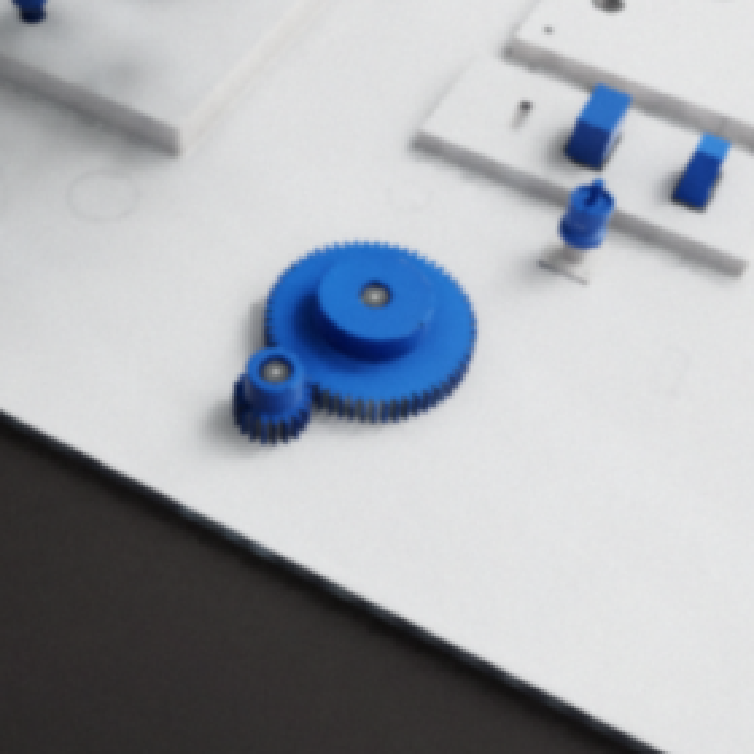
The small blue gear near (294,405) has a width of 2 cm.
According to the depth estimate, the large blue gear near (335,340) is 32 cm from the camera.
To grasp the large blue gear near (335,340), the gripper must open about 6 cm.
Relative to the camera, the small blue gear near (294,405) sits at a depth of 31 cm.
